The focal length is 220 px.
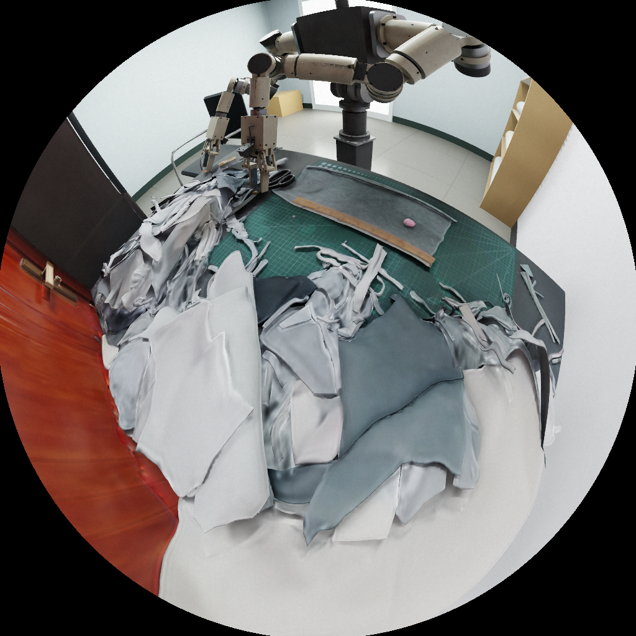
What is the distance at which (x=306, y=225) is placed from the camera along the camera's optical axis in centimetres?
43.4

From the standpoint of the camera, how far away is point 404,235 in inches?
15.82

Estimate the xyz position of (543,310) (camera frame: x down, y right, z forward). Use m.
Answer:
(-0.016, 0.498, 0.308)

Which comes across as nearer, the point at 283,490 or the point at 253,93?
the point at 283,490

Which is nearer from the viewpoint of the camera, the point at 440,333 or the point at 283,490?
the point at 283,490

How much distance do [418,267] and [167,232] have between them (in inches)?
21.62

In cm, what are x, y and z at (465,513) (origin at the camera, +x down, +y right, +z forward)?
(25.6, 19.2, 16.0)

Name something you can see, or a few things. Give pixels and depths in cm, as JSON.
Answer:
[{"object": "light grey fabric", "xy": [200, 453], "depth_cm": 17.7}]

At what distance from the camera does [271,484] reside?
20.1cm

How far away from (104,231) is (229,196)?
49.1cm

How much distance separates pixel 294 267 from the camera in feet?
1.29

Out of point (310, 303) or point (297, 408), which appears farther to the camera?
point (310, 303)

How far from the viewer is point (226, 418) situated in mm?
182

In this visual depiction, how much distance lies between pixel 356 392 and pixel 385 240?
11.62 inches

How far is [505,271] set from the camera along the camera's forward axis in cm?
35.5

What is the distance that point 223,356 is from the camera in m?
0.19

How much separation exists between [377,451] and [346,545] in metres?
0.11

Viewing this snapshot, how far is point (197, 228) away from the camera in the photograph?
43.1cm
